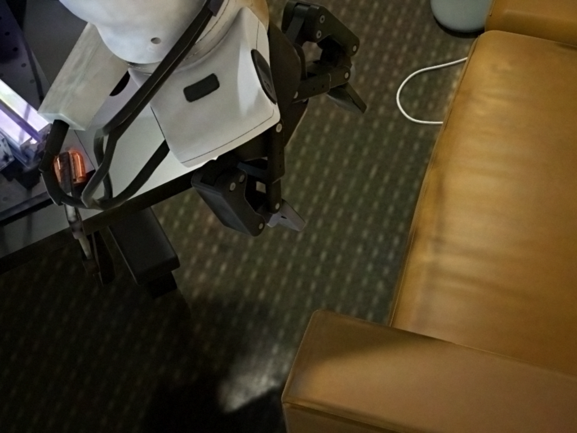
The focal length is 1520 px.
Work out which of pixel (150,281) and pixel (43,196) is closer to the camera.

Pixel (43,196), I think.

How far away does pixel (170,280) sit from the point where this was shot?

Around 2.25 m.

Tell me if pixel (117,393) is farther away than pixel (430,15). (Y/N)

N

